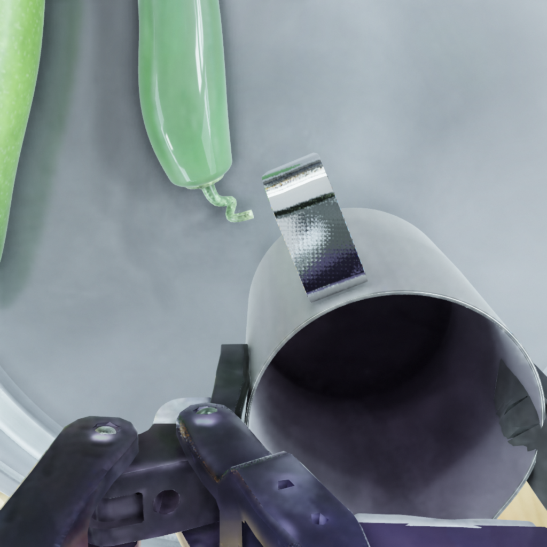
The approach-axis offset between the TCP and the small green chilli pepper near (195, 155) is 0.061 meters.
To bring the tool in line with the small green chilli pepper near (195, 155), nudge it left.
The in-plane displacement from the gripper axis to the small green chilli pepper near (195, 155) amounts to 0.055 meters to the left and 0.054 meters up.
